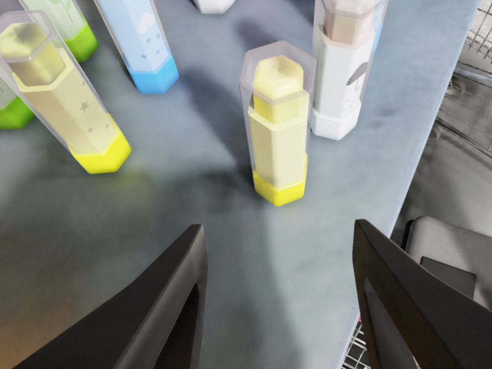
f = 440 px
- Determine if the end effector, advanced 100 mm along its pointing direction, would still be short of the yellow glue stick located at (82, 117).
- No.
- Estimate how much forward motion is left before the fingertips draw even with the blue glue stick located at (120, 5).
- 79 mm.
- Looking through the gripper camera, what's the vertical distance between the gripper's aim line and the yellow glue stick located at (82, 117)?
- 11 mm up.
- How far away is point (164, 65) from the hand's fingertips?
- 116 mm.
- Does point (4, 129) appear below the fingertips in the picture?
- No.
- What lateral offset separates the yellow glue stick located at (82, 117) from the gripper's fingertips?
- 69 mm to the left.
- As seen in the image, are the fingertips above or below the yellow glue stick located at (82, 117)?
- Below.
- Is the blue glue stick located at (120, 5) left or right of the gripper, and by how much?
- 57 mm to the left.
